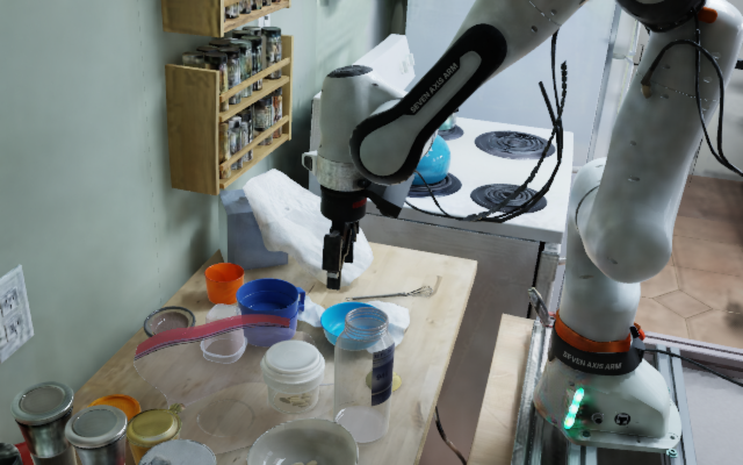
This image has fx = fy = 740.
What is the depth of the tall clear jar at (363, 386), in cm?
107.0
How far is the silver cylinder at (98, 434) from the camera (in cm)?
75.2
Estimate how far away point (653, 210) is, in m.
0.915
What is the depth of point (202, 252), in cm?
153.3
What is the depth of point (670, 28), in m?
0.854
